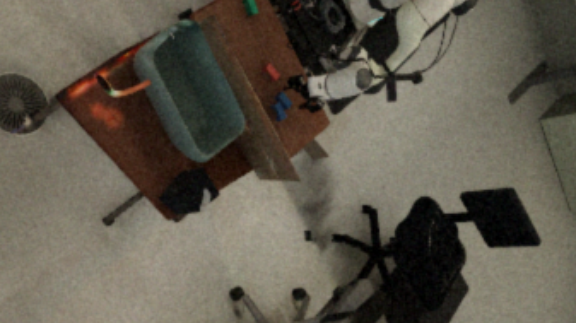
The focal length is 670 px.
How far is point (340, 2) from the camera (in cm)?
269.6
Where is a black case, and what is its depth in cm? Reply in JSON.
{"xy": [199, 185], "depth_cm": 216.1}
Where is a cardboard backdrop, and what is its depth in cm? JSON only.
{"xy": [269, 154], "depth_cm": 231.7}
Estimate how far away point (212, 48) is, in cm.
216.3
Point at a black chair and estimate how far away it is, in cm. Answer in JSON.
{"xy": [508, 229], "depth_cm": 336.5}
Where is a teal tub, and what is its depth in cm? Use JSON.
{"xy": [170, 76], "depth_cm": 225.7}
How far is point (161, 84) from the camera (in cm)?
207.2
